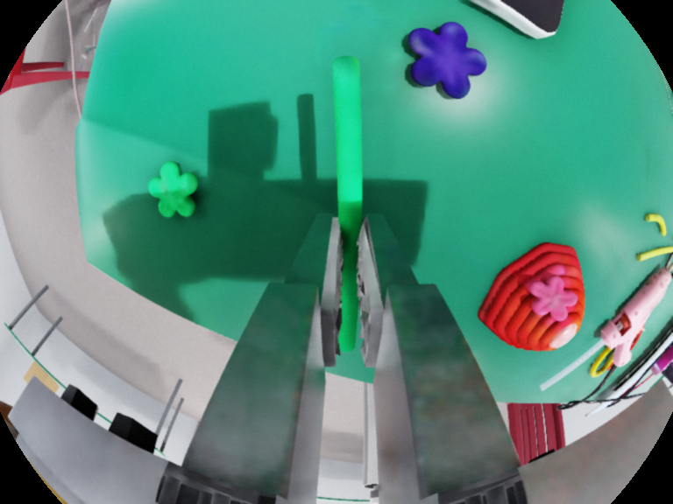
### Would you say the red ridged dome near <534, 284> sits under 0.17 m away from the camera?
yes

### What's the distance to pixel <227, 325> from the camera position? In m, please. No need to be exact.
0.17 m

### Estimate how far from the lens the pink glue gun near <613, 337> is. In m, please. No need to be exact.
0.13 m

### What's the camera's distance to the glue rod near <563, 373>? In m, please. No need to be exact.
0.17 m

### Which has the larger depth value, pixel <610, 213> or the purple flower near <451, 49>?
pixel <610, 213>

